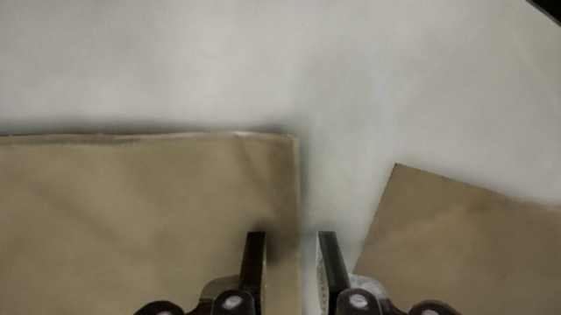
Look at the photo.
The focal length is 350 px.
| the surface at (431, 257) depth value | 14.6 cm |
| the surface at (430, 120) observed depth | 13.3 cm |
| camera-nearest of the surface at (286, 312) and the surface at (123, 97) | the surface at (123, 97) |
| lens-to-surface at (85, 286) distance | 15.3 cm |
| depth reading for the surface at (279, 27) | 12.3 cm |
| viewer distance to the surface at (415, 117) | 13.3 cm |
